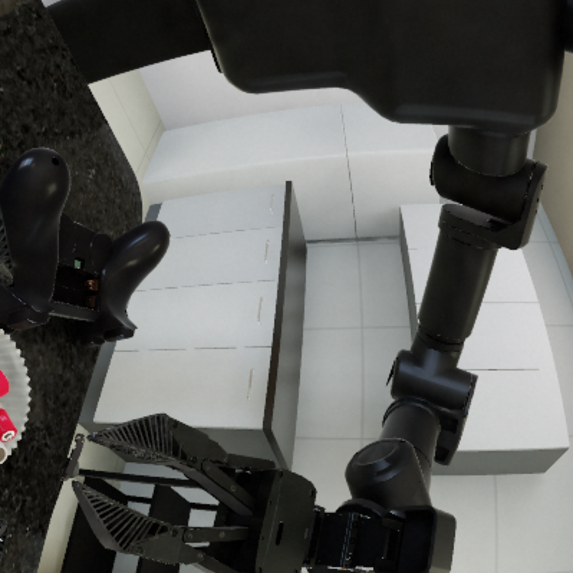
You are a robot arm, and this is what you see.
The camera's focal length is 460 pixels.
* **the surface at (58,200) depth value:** 20 cm
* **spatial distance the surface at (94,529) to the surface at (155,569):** 175 cm
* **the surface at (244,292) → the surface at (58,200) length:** 194 cm
